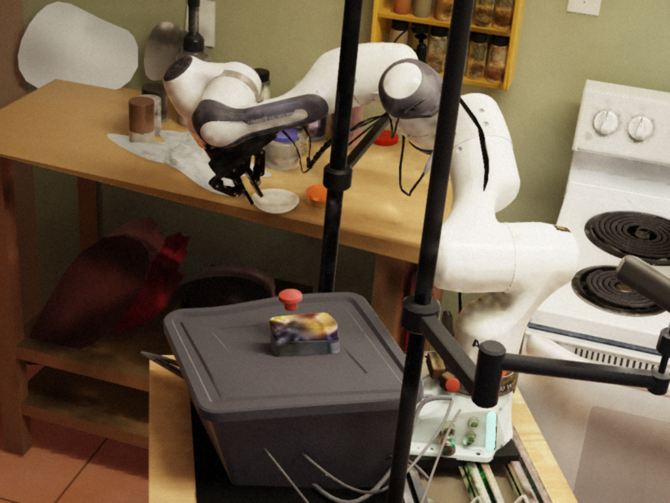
Input: Is the jar seen at (x=137, y=115) more remote from the camera than the point at (x=366, y=48)? (Y/N)
Output: Y
Input: Distance, the jar seen at (x=137, y=115) to the small white dish seen at (x=275, y=202) in meters? Tell me briefly.
Output: Roughly 0.43 m.
Input: Tell me how far it is between the point at (x=366, y=48) and the point at (x=578, y=237). Give it in meters. Answer in a sentence.
Output: The distance is about 0.68 m.
